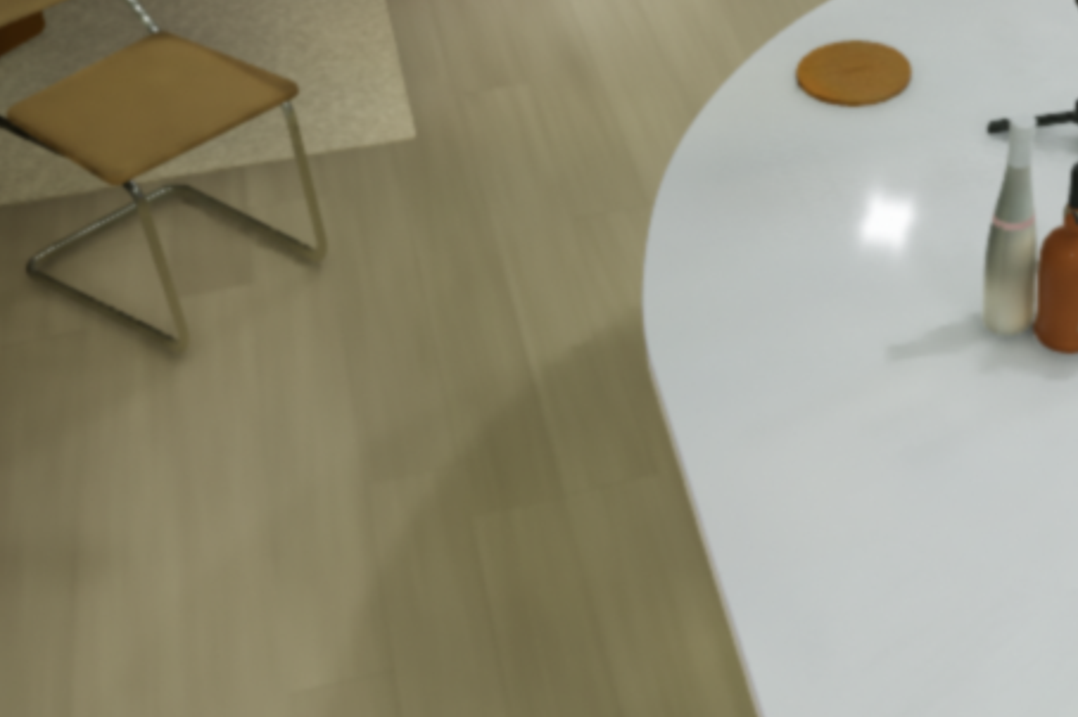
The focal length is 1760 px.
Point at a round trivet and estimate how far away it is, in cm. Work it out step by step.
Pixel: (863, 77)
Edge pixels: (796, 73), (911, 73)
Size in pixels = 911 − 796 = 115 px
Physical size ≈ 17.9 cm
Depth = focal length × physical size / size in pixels = 1760 × 17.9 / 115 = 273.9 cm
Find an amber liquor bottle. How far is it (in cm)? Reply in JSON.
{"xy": [1064, 259], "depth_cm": 213.0}
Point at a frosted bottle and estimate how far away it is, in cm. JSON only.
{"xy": [1003, 248], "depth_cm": 216.6}
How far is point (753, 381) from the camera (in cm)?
220.6
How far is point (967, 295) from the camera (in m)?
2.319
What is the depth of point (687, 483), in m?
2.090
